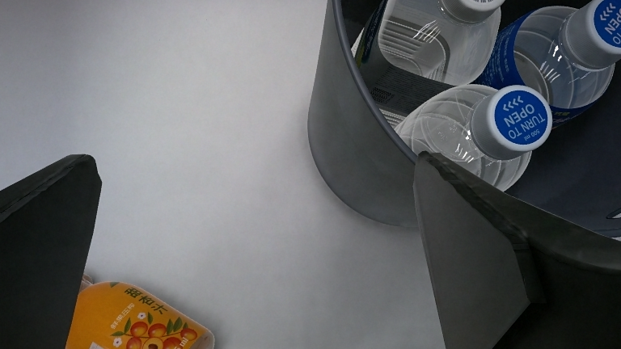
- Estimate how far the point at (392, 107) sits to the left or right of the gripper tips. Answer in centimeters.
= 7.5 right
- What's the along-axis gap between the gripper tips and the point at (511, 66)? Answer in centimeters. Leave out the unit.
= 12.4
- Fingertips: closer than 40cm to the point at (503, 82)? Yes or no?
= yes
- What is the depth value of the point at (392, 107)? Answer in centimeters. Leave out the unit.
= 38.5
